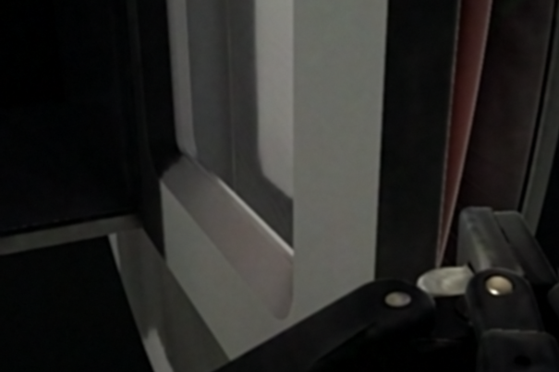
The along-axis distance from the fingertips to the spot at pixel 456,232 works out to 5.2cm.
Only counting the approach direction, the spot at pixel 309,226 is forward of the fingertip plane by 3.3cm.
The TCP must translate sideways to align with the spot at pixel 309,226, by 4.5cm left.
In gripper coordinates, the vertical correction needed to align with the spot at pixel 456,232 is 2.1cm down.
